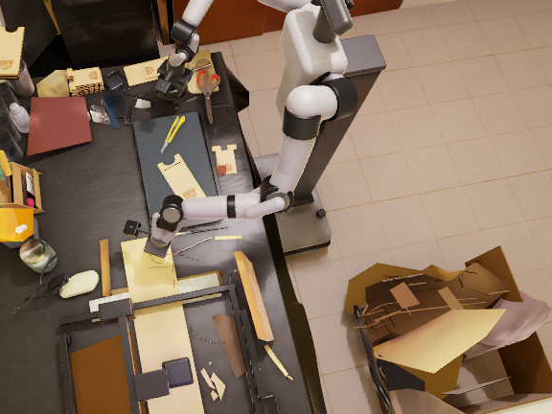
the reddish-brown sheet at (x=57, y=119) real width = 20 cm.
depth of the black laser engraver at (x=173, y=370) = 141 cm.
farther one between the leaning wooden board at (x=249, y=279) and the reddish-brown sheet at (x=57, y=119) = The reddish-brown sheet.
the black laser engraver at (x=173, y=370) ↔ the closed laptop at (x=157, y=132) distance = 79 cm.
